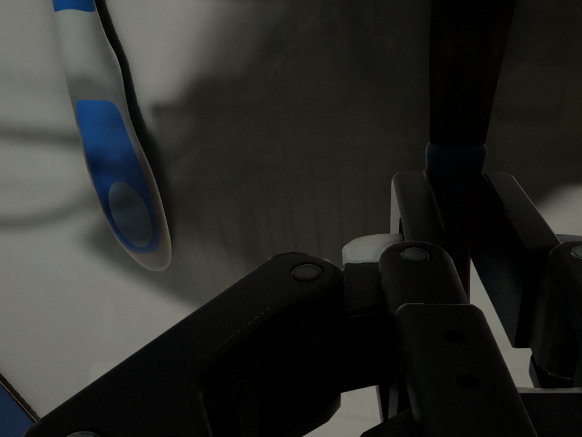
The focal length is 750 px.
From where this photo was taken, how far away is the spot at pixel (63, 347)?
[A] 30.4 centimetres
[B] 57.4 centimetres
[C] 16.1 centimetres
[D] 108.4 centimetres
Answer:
[A] 30.4 centimetres
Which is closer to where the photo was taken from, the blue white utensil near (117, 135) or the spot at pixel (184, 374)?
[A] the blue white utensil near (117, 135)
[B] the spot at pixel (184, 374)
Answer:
[B] the spot at pixel (184, 374)
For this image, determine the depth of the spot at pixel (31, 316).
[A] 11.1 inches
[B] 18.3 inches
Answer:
[A] 11.1 inches
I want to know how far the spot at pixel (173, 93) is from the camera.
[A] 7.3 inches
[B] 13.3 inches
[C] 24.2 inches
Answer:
[A] 7.3 inches
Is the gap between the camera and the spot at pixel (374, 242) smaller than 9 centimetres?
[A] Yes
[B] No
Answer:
[B] No
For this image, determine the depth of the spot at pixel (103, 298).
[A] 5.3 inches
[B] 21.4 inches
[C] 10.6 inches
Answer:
[C] 10.6 inches
